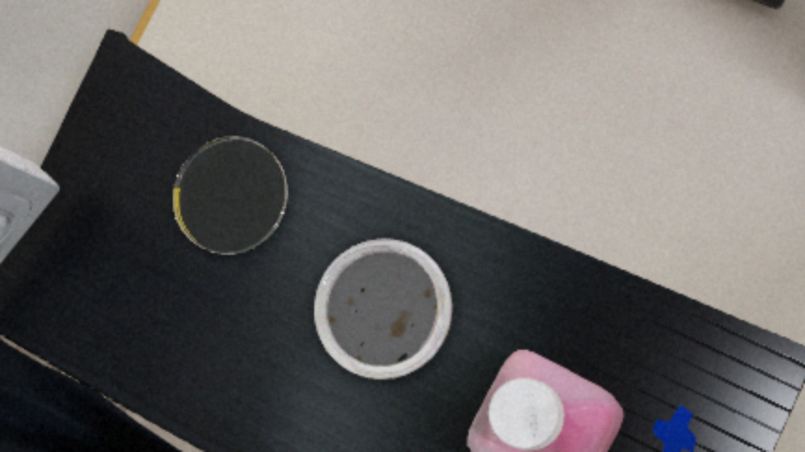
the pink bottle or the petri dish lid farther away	petri dish lid
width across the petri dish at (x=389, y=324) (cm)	10.0
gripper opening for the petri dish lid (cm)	9.1
